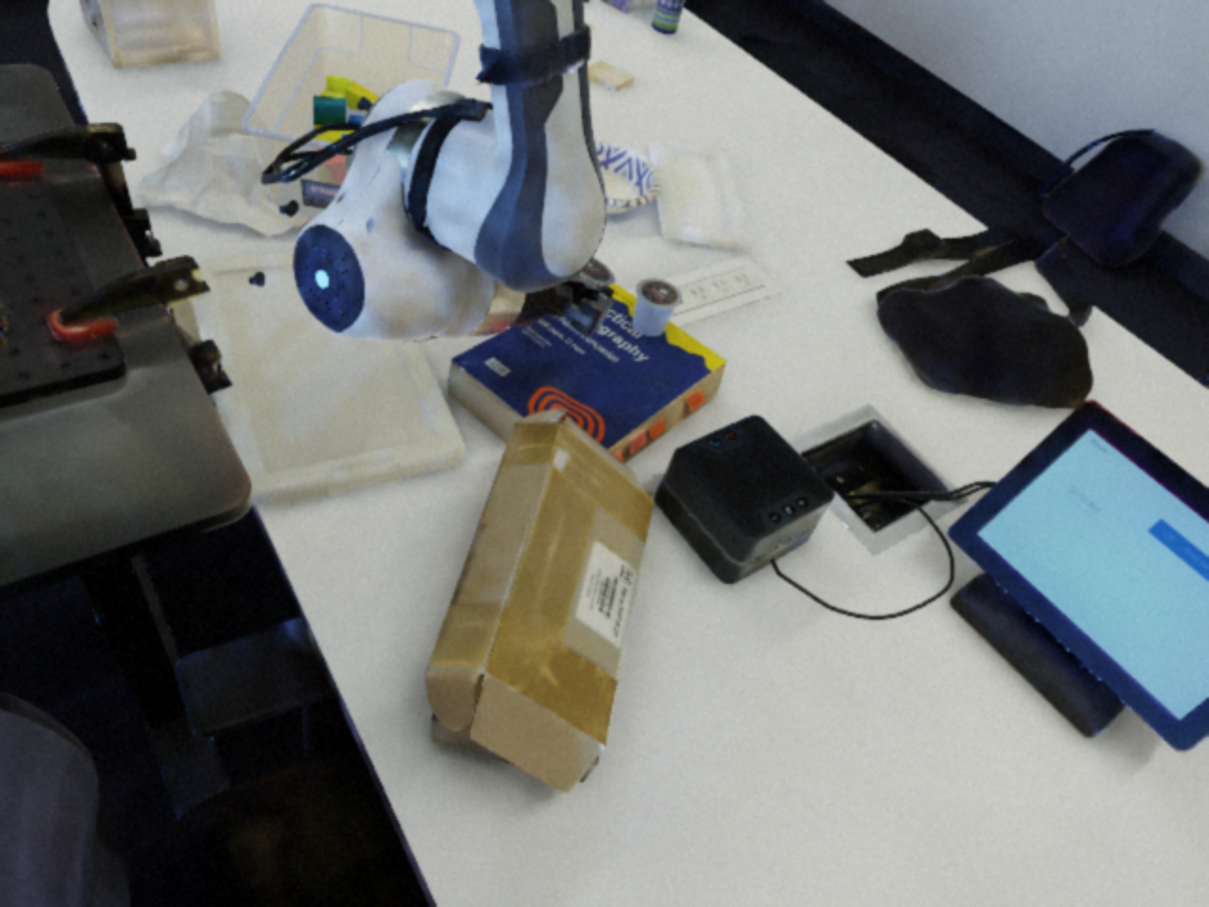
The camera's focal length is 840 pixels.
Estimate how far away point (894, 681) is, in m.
0.754
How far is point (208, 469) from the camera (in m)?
0.579
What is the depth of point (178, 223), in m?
0.953
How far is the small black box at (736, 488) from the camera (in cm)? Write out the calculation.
Actual size ≈ 14.0 cm
Edges: (695, 440), (790, 551)
Size in pixels = √((790 − 695)² + (551 − 440)²) = 146 px
Depth = focal length × actual size ÷ size in pixels = 840 × 14.0 ÷ 146 = 80.5 cm
